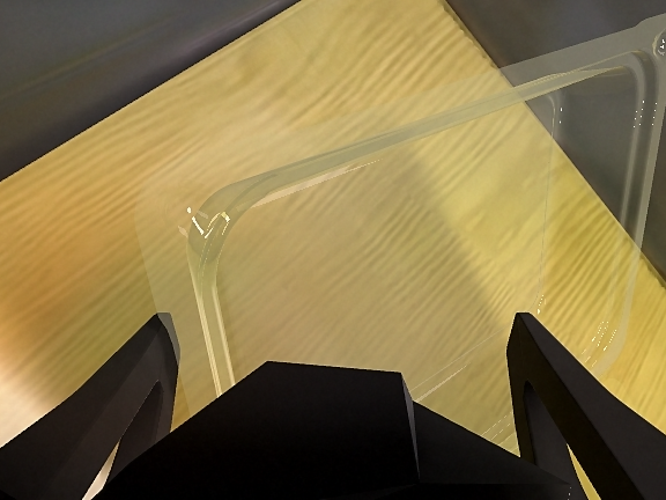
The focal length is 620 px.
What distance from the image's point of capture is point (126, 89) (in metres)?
0.312

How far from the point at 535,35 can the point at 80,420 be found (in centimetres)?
35.8

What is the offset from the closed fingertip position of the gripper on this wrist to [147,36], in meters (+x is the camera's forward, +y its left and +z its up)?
(0.146, 0.087, 0.116)

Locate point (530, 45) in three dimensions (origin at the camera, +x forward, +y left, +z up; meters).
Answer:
(0.385, -0.123, 0.127)

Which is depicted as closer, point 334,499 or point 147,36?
point 334,499

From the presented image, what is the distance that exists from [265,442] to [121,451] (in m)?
0.121

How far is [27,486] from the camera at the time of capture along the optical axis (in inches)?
3.40

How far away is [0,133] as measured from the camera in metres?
0.267

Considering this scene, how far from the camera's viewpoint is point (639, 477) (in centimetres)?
8.6

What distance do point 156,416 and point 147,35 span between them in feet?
0.691

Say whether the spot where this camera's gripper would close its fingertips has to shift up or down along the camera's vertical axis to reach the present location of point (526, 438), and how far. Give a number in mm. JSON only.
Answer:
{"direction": "down", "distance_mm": 21}

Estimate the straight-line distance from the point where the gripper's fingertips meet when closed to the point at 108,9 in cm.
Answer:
18.7

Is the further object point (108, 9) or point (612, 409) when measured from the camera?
point (108, 9)

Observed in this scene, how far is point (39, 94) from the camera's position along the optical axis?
0.266 m

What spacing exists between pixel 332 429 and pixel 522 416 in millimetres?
123

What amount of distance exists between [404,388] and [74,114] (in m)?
0.309

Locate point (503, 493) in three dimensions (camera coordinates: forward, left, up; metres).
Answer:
(0.020, -0.005, -0.008)

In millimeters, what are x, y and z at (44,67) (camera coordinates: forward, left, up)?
(256, 117, 74)

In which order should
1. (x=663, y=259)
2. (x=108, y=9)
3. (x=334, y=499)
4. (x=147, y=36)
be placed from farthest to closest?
(x=663, y=259), (x=147, y=36), (x=108, y=9), (x=334, y=499)

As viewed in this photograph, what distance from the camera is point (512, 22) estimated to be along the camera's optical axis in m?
0.380

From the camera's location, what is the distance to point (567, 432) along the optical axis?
0.353 feet

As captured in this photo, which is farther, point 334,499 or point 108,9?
point 108,9

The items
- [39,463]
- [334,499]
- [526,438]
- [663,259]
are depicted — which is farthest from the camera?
[663,259]

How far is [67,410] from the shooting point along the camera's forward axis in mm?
103

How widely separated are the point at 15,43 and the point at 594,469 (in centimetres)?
23.9

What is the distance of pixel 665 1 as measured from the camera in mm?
320

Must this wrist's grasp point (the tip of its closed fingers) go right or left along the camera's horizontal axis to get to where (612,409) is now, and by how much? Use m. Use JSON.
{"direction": "right", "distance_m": 0.044}
